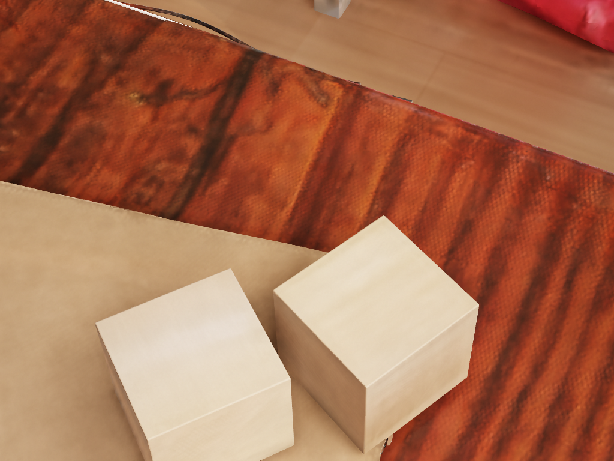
The distance between the lens and the wooden block seen at (166,365) is 49 cm.
The segment joining the wooden block seen at (166,365) and point (54,71) has a length of 25 cm.
Measured point to point, point (263,94) and point (393,340) are 21 cm apart.
The distance from point (45,13) to point (516,406) is 35 cm.
Out of point (198,160) and point (516,406), the one further from the camera is point (198,160).
Of point (472,283) and point (393,340), the one sitting further away is point (472,283).
